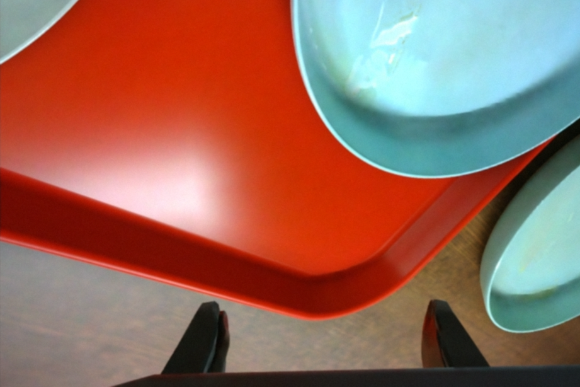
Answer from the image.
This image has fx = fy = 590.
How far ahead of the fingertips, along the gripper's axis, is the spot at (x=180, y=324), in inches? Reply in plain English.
To be level with the spot at (x=180, y=324), the gripper must still advance 3 inches.

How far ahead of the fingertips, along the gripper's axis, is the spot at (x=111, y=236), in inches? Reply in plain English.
To be level with the spot at (x=111, y=236), the gripper must still advance 3 inches.

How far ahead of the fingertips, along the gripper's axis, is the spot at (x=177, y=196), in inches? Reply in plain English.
To be level with the spot at (x=177, y=196), the gripper must still advance 4 inches.

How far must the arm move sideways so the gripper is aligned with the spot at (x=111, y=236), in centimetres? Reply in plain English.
Relative to the jaws, the side-to-side position of the spot at (x=111, y=236) is 8 centimetres left.

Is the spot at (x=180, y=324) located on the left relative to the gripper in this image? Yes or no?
yes

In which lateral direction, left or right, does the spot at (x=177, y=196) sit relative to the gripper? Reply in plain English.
Compared with the jaws, the spot at (x=177, y=196) is off to the left.

